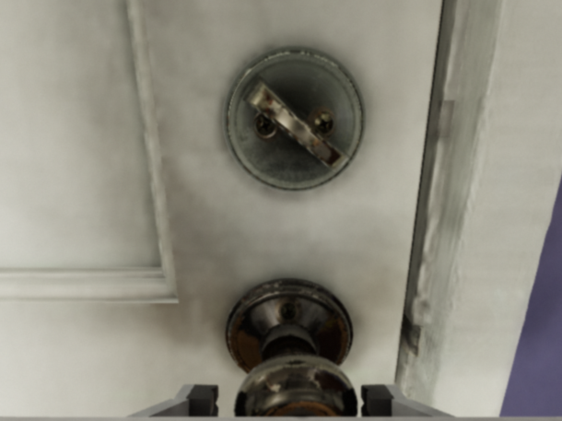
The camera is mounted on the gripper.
the spot at column 179, row 310 depth value: 8 inches
the spot at column 269, row 126 depth value: 6 inches
the spot at column 118, row 246 depth value: 8 inches
the spot at column 202, row 100 depth value: 6 inches
the spot at column 168, row 243 depth value: 7 inches
the spot at column 263, row 0 depth value: 6 inches
measured depth of the spot at column 252, row 216: 7 inches
